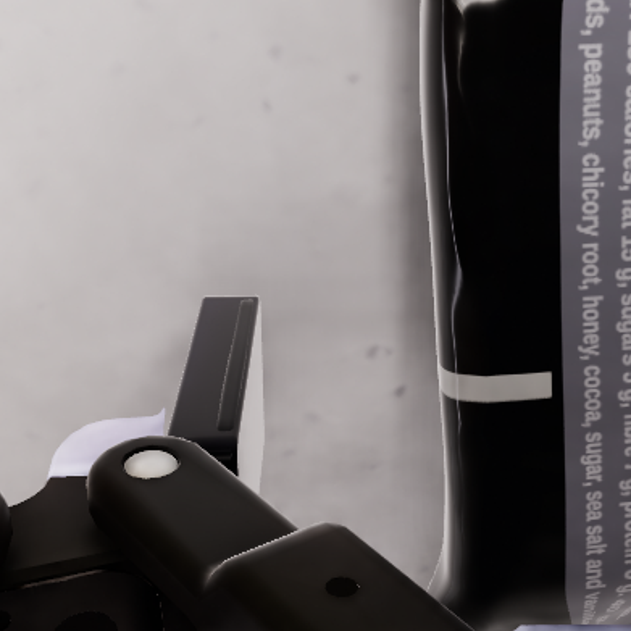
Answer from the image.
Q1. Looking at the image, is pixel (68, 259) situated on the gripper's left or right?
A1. left

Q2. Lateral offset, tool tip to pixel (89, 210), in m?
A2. left by 0.064 meters

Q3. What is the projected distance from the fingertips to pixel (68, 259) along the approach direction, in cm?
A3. 1.8 centimeters

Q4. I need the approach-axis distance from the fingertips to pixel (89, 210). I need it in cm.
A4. 1.8 centimeters

